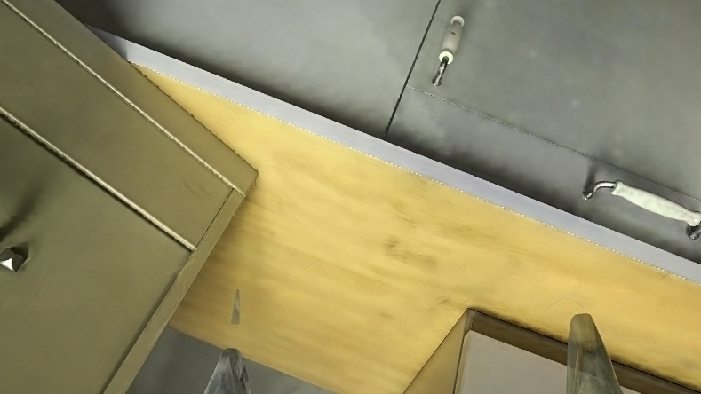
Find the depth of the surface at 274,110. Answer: ~528 mm
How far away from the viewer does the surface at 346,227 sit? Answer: ~615 mm
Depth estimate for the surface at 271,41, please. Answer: ~631 mm
